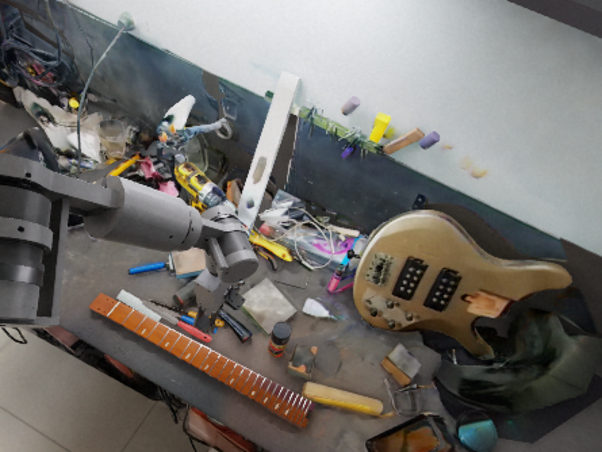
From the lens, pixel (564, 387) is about 100.4 cm away.
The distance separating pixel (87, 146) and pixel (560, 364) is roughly 137.0 cm.
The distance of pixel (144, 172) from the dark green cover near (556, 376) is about 118.3 cm.
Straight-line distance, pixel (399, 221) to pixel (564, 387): 56.6 cm.
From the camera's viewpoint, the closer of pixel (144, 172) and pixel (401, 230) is pixel (401, 230).
